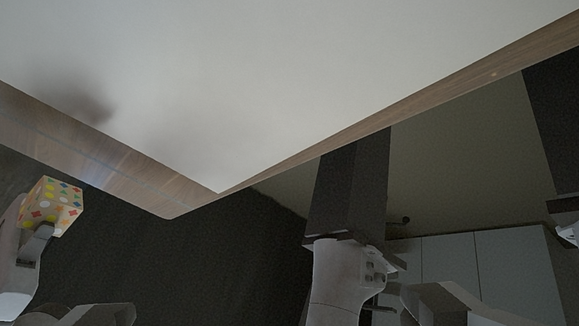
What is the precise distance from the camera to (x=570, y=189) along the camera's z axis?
393 mm

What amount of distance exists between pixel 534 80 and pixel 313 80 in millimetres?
433

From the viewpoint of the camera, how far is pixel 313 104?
1.116 ft

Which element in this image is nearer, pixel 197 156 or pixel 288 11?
pixel 288 11

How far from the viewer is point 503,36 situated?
0.235 meters

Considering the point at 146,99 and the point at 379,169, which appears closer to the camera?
the point at 146,99

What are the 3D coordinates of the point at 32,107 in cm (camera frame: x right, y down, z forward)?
(-48.4, -10.4, 52.5)

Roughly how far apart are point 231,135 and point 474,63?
302mm

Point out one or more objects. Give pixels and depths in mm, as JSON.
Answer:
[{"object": "cube", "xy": [67, 198], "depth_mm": 397}]

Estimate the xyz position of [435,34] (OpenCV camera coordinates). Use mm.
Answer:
(119, -106, 244)

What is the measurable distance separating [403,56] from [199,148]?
341 mm

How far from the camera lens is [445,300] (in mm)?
77

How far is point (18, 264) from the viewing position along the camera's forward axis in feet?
1.197

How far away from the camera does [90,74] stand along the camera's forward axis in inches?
15.16

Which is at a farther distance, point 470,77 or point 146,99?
point 146,99

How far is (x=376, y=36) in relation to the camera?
0.842ft

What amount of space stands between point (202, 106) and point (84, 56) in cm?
15.8

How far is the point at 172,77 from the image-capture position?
1.167 feet
